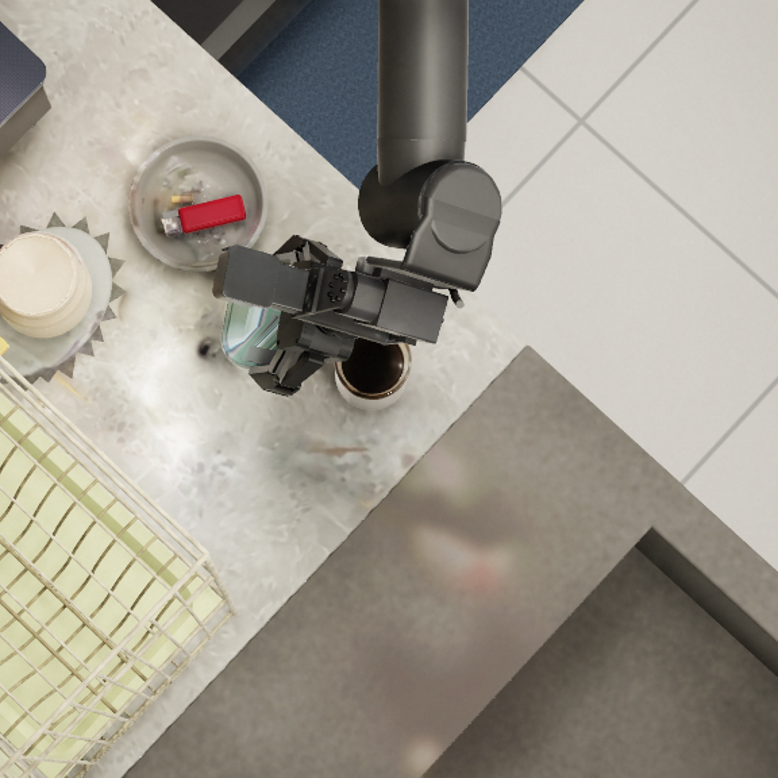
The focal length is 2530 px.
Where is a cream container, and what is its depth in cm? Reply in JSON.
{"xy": [50, 295], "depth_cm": 230.4}
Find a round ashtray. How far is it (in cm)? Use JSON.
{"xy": [185, 169], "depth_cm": 240.3}
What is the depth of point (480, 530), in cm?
235.1
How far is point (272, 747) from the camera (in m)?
2.326
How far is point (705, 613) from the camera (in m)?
2.490
